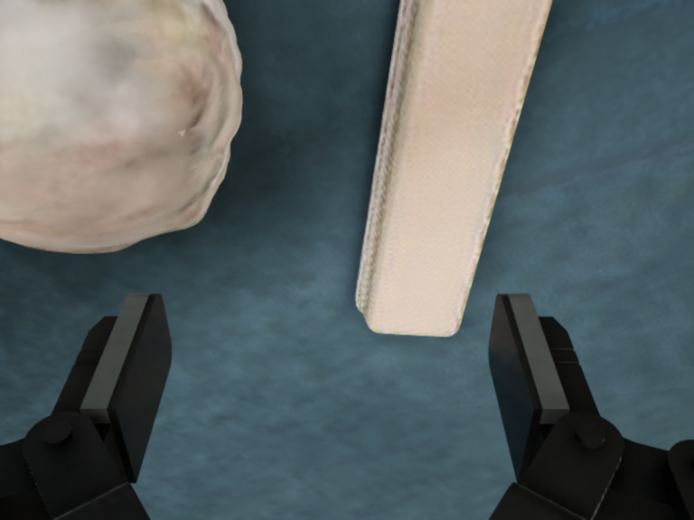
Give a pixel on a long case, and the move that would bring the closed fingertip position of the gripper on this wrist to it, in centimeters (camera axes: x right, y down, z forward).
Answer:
[468,128], offset (4.8, -6.1, 8.7)

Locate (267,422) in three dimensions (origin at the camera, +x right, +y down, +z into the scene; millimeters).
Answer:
(-44, 91, 392)

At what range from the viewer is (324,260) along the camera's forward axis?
1.059ft

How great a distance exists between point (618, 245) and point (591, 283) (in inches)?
0.96

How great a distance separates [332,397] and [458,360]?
7.2cm

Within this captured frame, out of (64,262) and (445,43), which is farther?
(64,262)

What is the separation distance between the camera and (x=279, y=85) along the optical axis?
0.883ft

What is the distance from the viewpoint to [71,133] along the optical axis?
0.603 feet

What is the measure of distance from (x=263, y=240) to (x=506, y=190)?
10.9 cm

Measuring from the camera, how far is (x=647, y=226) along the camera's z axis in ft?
1.041

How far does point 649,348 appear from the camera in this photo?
36.7 cm

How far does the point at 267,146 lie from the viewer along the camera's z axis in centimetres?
28.5

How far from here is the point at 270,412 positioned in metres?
0.387

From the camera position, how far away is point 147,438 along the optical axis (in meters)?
0.150

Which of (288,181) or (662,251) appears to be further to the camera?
(662,251)

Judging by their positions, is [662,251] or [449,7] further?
[662,251]

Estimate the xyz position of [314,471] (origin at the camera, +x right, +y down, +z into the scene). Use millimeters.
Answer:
(-19, 128, 422)

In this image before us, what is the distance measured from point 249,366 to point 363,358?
59mm
